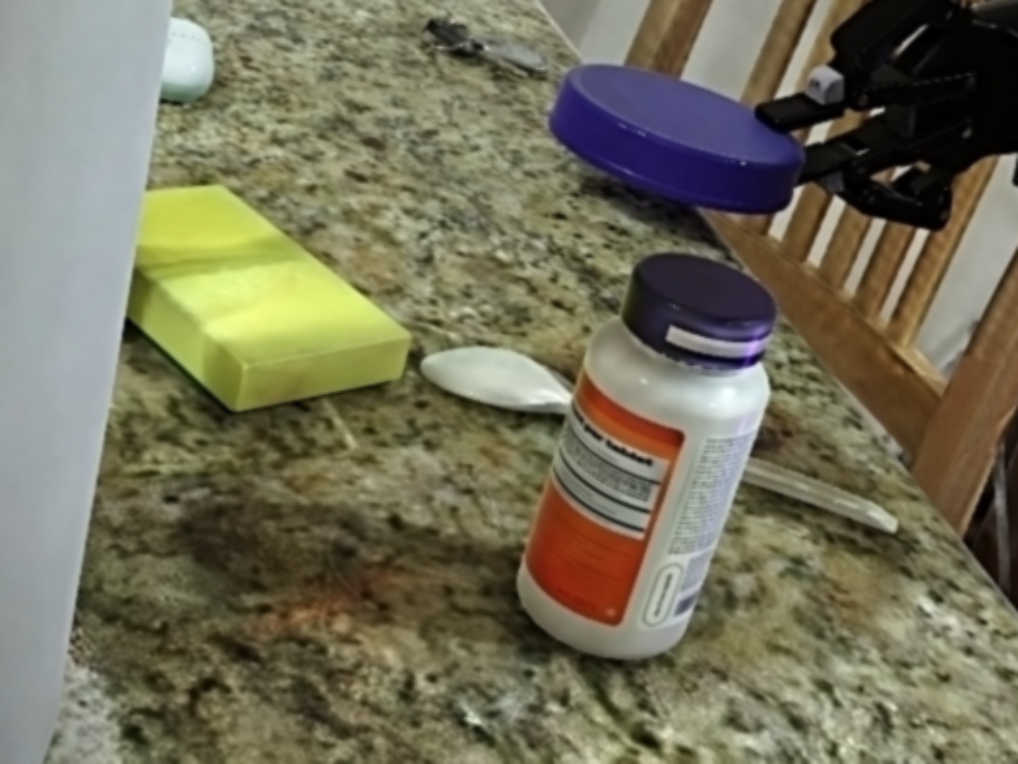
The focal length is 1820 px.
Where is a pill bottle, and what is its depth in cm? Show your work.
Location: (651, 457)
Edges: (551, 466), (723, 524)
Apparent size = √((723 - 551)² + (524 - 466)²) = 182 px
Physical size ≈ 4.9 cm
Distance = focal length × physical size / apparent size = 1820 × 4.9 / 182 = 49.0 cm
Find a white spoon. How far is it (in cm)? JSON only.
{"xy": [477, 368], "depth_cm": 60.6}
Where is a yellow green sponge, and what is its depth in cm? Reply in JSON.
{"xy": [312, 323], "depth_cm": 57.9}
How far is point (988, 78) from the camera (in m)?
0.868
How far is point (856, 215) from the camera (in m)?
1.423
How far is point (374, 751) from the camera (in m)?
0.439
